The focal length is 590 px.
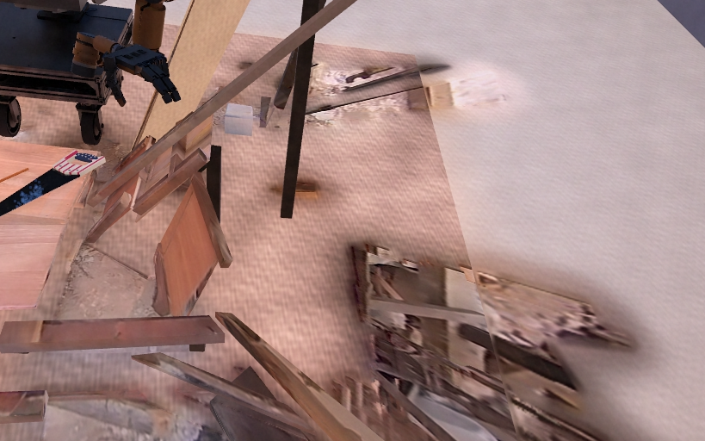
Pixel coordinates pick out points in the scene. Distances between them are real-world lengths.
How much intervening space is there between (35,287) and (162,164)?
2.164 feet

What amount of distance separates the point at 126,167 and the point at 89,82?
15.36 inches

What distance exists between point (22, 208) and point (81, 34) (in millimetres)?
634

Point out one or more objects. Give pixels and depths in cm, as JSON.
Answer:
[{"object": "brown wooden beam", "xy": [145, 332], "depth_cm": 184.7}, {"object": "hand saw", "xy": [66, 175], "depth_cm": 222.1}, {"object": "pale block", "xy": [243, 114], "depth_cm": 281.9}]

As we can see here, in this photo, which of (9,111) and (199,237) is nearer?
(199,237)

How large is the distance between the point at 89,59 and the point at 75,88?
0.403 m

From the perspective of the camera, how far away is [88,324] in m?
1.836

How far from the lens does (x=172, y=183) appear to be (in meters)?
2.013

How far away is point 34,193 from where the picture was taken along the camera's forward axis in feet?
6.977

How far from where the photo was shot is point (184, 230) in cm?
201.2

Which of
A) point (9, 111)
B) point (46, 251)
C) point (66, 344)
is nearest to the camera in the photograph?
point (66, 344)

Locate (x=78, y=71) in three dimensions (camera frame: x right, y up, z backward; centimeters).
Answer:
(-95.2, 51.5, -207.0)

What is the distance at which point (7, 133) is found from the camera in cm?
246.4

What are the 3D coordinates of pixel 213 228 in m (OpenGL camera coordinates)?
(-0.437, -0.026, -1.862)

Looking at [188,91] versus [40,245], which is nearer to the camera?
[40,245]

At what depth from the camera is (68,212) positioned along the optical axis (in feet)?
6.886

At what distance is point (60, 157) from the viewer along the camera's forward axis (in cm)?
230.5

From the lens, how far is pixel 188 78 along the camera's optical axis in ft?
7.747
